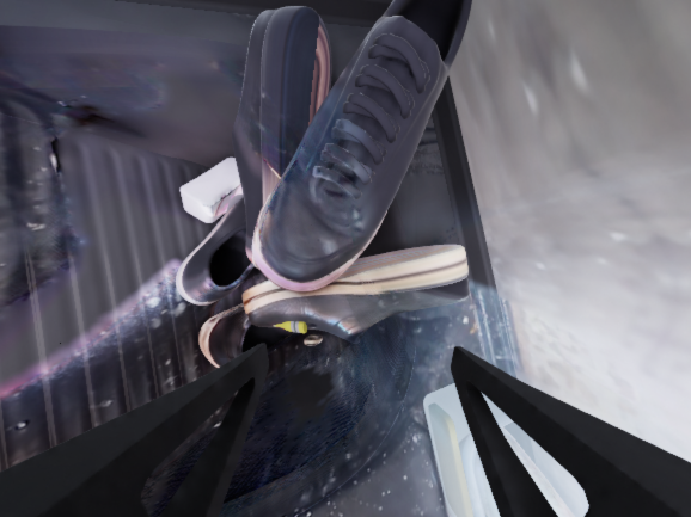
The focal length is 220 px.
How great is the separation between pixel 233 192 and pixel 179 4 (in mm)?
179

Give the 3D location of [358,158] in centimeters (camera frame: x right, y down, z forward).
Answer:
(1.1, -6.9, 15.6)

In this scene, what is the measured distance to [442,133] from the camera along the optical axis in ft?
0.87

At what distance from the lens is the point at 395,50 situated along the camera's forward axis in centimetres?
13.2

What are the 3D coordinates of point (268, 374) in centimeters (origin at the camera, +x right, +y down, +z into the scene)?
(-11.2, 17.8, 34.1)

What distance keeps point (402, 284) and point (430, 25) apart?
24.9 centimetres

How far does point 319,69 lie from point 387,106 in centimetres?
11.2

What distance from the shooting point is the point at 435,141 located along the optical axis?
26.8 centimetres

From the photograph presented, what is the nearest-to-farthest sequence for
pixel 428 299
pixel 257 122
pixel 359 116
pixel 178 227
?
pixel 359 116
pixel 428 299
pixel 257 122
pixel 178 227

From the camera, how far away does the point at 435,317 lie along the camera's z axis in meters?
0.24

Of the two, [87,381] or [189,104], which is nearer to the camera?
[87,381]

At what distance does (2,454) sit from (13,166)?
23.6 centimetres

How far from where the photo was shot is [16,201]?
214 mm

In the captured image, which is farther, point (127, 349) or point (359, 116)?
point (127, 349)

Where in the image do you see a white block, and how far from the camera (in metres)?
(222,194), 0.303 metres

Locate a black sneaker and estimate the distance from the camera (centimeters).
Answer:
(365,133), 14.6 centimeters

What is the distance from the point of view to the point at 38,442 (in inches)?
7.66

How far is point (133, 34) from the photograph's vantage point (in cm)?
21.1

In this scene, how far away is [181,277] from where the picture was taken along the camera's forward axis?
0.880 ft
